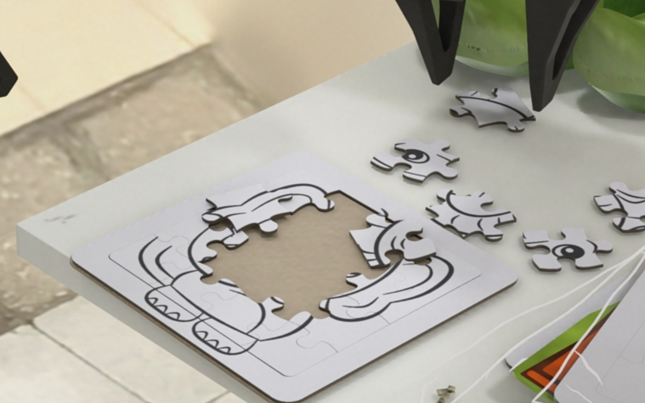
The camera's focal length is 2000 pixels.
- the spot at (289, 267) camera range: 0.79 meters
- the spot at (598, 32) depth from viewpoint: 0.89 meters
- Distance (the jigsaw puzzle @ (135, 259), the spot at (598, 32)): 0.24 meters
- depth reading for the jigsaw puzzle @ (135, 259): 0.79 meters
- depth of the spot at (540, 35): 0.84 meters
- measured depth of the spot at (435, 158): 0.87 meters
